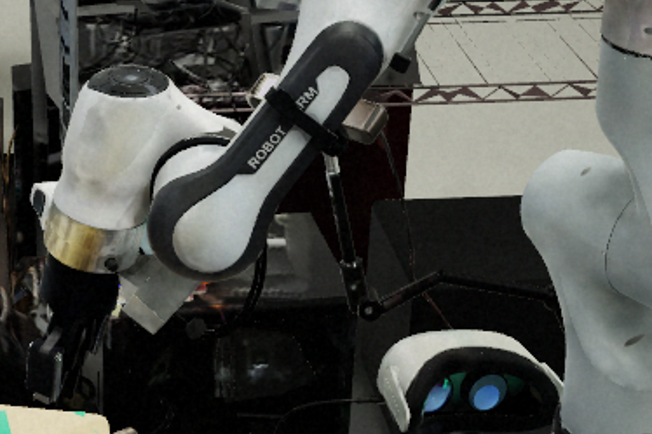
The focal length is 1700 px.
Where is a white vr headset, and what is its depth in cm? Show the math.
Location: (487, 366)
Edge pixels: (376, 383), (559, 379)
Apparent span = √((559 - 376)² + (383 - 379)²) = 183 px
True span ≈ 19.8 cm
Depth = focal length × true span / apparent span = 1700 × 19.8 / 183 = 183.9 cm
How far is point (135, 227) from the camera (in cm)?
150.8
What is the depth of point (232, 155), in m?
1.381
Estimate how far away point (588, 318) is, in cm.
153.5
